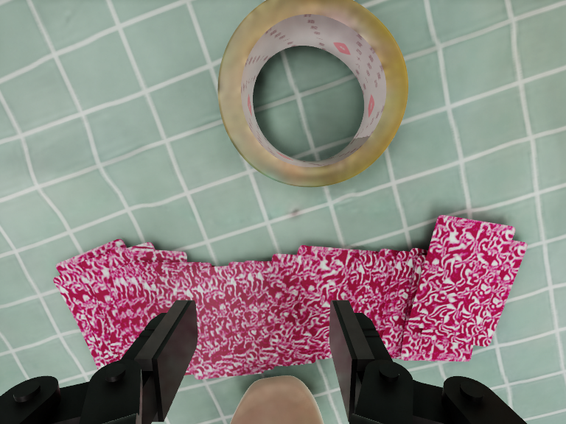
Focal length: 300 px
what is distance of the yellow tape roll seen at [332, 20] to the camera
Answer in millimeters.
151
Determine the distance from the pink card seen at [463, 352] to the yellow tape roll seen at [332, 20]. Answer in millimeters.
252
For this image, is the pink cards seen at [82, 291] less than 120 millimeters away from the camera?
No.
